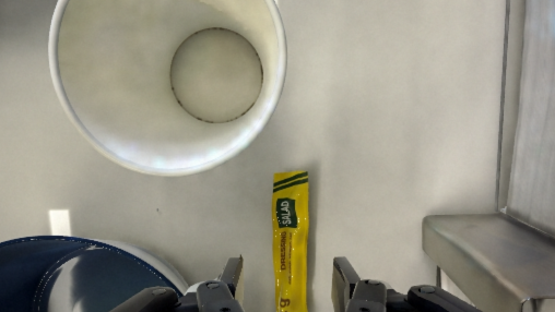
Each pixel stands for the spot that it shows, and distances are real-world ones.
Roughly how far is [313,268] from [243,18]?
173 mm

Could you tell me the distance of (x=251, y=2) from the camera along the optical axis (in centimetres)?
16.2

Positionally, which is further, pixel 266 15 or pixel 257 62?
pixel 257 62

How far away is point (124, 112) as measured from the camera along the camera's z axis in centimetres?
18.1

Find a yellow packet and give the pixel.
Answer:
[286,202]

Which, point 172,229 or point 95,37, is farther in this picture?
point 172,229

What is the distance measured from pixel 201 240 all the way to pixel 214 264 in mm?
20

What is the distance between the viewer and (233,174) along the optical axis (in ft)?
0.873

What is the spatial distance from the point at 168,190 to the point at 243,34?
0.116m

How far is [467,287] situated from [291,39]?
6.97 inches

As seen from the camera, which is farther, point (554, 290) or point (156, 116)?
point (156, 116)

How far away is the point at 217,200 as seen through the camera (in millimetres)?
269

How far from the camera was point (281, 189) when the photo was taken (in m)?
0.264

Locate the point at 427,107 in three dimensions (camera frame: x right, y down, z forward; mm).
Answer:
(99, -32, 256)

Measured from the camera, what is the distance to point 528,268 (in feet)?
0.593

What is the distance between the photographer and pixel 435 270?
27.2cm

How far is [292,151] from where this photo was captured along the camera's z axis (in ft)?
0.862

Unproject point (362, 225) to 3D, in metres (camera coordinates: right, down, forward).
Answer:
(0.058, 0.048, 0.269)
